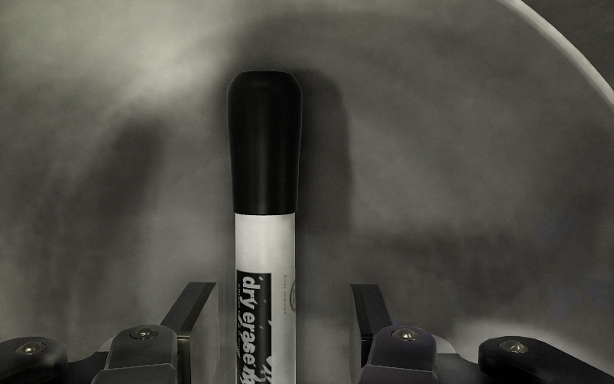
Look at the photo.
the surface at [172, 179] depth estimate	167 mm
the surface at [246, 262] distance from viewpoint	147 mm
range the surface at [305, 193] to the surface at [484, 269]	54 mm
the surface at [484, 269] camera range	165 mm
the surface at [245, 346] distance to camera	149 mm
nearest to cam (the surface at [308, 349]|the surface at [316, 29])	the surface at [316, 29]
